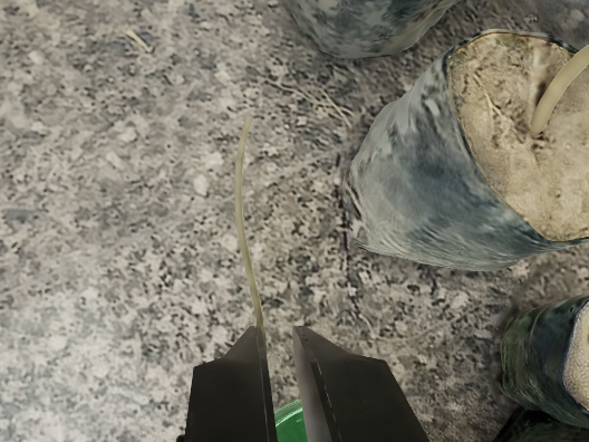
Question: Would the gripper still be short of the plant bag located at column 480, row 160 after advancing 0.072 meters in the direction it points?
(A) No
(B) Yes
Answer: B

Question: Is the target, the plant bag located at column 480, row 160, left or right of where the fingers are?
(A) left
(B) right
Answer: B

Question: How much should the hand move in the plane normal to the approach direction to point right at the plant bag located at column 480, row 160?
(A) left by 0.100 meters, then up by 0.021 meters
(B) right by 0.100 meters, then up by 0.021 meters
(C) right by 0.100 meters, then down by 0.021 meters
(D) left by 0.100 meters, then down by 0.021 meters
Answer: B

